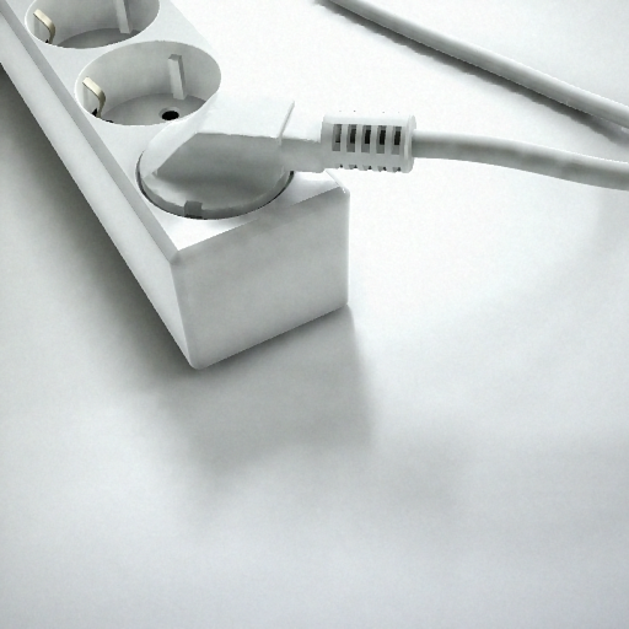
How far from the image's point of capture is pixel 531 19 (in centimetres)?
35.9

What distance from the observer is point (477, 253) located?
278 millimetres

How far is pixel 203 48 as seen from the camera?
27.7 cm

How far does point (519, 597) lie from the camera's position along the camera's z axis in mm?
208

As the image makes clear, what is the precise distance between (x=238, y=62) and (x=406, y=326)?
0.445ft

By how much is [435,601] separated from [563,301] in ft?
0.313

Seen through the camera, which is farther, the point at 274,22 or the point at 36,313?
the point at 274,22

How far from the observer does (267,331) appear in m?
0.254

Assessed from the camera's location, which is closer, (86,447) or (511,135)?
(86,447)

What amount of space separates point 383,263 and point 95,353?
0.083 metres

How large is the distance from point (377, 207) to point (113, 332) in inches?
3.42

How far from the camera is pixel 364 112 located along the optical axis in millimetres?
223

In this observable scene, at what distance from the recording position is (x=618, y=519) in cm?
22.0

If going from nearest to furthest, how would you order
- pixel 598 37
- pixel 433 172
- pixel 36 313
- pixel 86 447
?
pixel 86 447, pixel 36 313, pixel 433 172, pixel 598 37

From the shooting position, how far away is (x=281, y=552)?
0.217 metres

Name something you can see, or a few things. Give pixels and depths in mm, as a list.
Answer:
- kettle power cord [436, 148]: 220 mm

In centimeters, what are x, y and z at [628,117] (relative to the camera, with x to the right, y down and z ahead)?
(9.8, -6.1, 30.5)

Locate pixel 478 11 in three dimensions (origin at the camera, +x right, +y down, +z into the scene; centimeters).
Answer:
(6.1, -11.2, 36.3)
